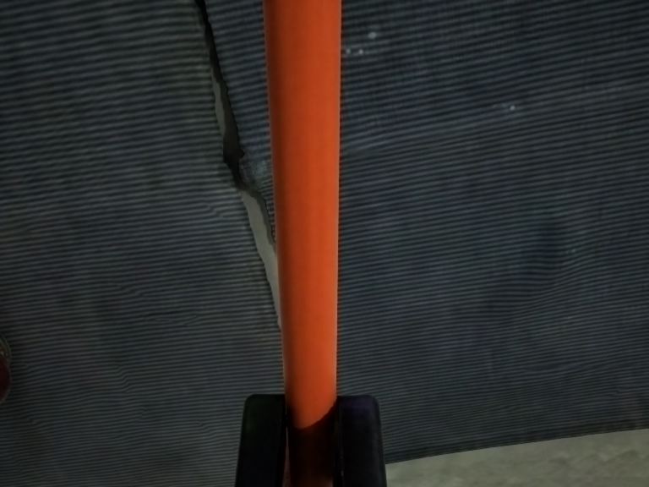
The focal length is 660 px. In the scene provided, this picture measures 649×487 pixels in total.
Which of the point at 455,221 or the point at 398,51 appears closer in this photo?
the point at 398,51

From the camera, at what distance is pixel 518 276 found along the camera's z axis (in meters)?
0.306

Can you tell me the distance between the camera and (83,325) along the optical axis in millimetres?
325

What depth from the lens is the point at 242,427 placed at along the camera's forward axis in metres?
0.103

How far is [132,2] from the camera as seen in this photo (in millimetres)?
232

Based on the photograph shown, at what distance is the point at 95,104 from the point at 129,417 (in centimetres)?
18.8

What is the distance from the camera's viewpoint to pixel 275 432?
0.101m

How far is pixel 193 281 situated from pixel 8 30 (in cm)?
12.9

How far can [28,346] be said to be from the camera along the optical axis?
0.334 metres

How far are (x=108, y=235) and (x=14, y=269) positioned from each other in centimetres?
5.1

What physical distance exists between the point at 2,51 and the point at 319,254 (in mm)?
210

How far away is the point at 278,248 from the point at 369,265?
21.6cm

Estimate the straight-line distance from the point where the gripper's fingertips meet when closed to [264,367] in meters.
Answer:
0.232

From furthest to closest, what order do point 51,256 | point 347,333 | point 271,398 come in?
point 347,333 > point 51,256 > point 271,398

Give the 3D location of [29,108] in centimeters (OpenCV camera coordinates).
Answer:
(-11.5, -5.3, 25.7)

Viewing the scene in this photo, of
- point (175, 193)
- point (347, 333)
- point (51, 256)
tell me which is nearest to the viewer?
point (175, 193)

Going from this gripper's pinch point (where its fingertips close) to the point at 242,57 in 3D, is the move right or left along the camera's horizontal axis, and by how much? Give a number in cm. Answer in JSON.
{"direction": "left", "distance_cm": 2.8}

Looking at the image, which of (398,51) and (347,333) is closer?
(398,51)

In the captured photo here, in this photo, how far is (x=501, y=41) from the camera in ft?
0.789

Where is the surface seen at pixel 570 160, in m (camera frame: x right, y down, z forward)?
(0.101, -0.034, 0.270)

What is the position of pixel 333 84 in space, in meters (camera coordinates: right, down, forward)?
(0.001, -0.018, 0.074)

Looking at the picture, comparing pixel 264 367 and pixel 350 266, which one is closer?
pixel 350 266

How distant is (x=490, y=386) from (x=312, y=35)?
31.1 cm

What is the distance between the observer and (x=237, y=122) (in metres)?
0.256

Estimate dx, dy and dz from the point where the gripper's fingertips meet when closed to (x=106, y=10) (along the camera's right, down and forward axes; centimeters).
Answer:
(-7.5, -11.5, 11.9)

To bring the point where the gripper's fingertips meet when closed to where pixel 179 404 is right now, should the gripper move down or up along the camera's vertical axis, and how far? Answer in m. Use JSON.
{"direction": "down", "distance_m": 0.056}

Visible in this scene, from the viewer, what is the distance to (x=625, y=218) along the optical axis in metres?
0.287
